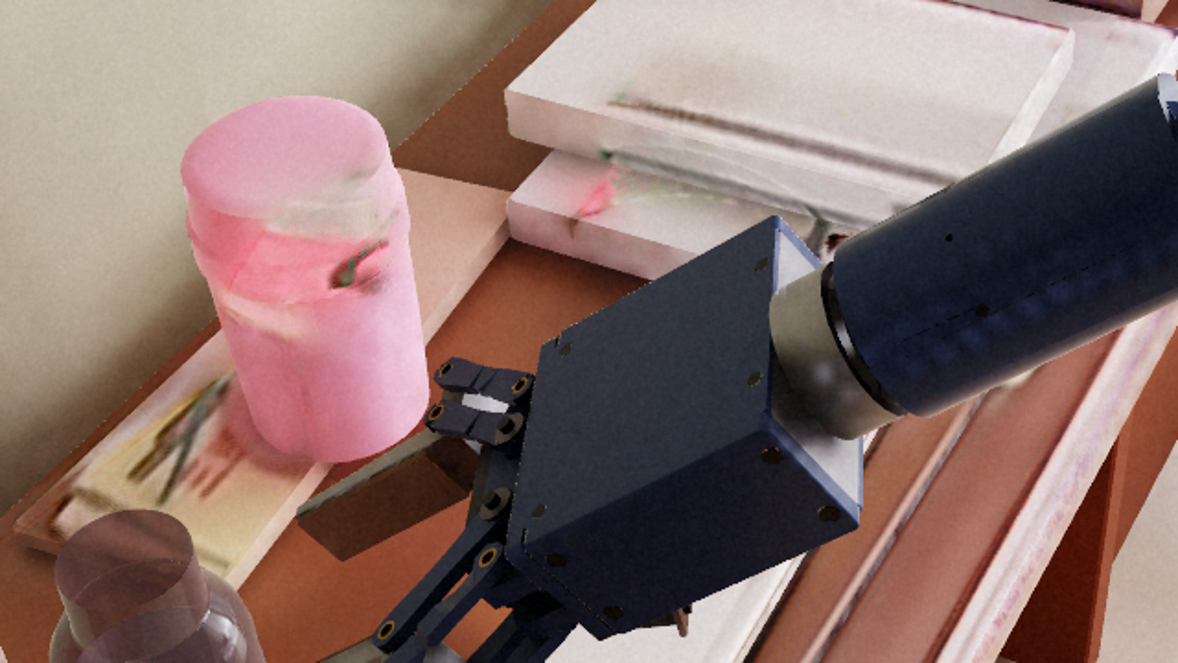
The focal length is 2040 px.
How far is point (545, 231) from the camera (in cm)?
89.0
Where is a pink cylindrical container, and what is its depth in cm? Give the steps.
Position in the image: (343, 256)
Opposite edges: (259, 101), (376, 452)
Size in pixels = sqrt((376 - 259)^2 + (452 - 101)^2) = 370 px
Actual size ≈ 14.2 cm
Depth = focal length * actual size / size in pixels = 2040 * 14.2 / 370 = 78.3 cm
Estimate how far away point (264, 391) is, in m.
0.773
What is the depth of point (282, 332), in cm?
74.6
